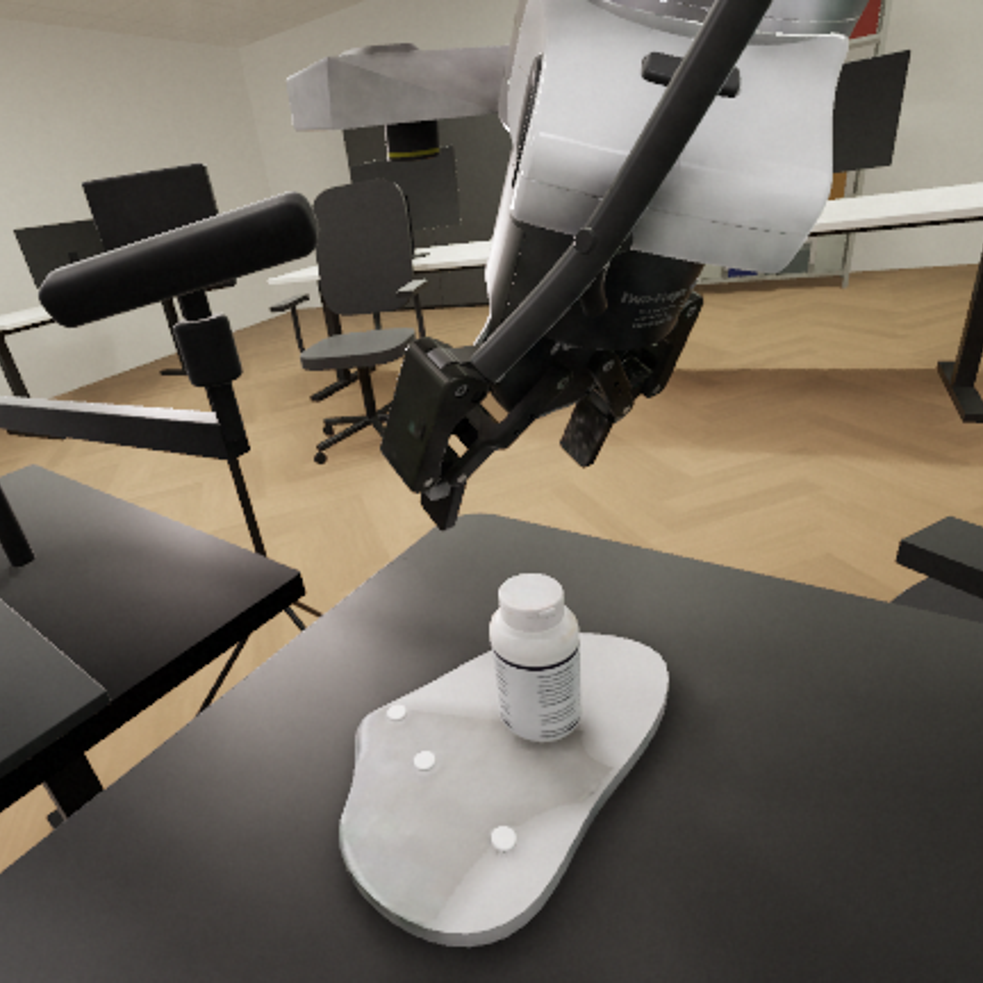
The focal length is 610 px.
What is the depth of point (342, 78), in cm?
19.8
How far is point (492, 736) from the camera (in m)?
0.406
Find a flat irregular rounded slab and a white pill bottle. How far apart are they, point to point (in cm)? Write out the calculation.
Flat irregular rounded slab: at (488, 818), depth ≈ 35.4 cm
White pill bottle: at (540, 715), depth ≈ 38.1 cm
Offset in the image plane ≈ 6.2 cm
Depth offset = 38.1 - 35.4 = 2.7 cm
Distance = √(offset in the image plane² + depth offset²) = √(6.2² + 2.7²) = 6.8 cm
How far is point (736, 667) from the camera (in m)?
0.442
